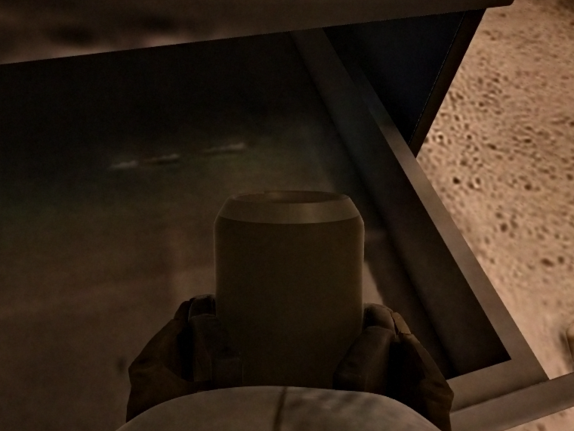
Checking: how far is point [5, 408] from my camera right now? The camera is separated from point [5, 408] by 313 millimetres.
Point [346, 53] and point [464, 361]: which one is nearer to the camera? Depth-wise, of point [346, 53] and point [464, 361], the nearer is point [464, 361].
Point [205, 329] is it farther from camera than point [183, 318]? no
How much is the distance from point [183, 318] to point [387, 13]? A string stretched from point [183, 318] to point [387, 13] would measure 222 millimetres.
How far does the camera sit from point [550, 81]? Along the camera's viewing axis, point [550, 81] is 836 millimetres out.
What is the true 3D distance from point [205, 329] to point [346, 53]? The straight-line distance between point [205, 329] and point [346, 53] is 409 millimetres.
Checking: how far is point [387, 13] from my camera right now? The depth of point [387, 13] is 254 millimetres.
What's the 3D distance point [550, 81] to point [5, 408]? The distance of point [550, 81] from point [5, 408] is about 1037 millimetres.
